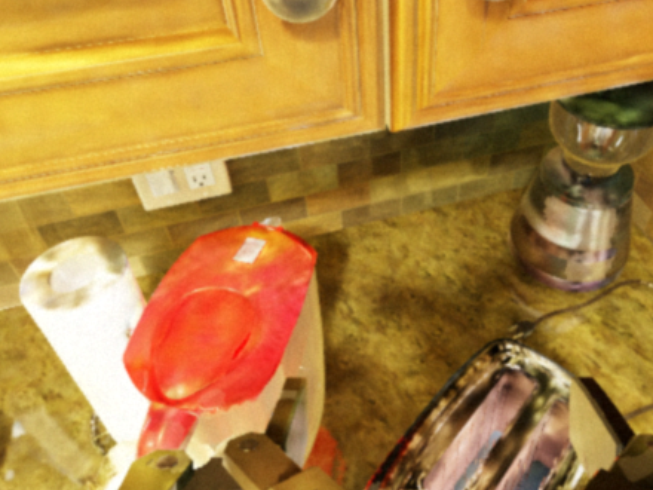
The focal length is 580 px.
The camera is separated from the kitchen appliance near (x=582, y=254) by 31.1 in.
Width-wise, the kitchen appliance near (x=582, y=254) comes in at 6.4 in.
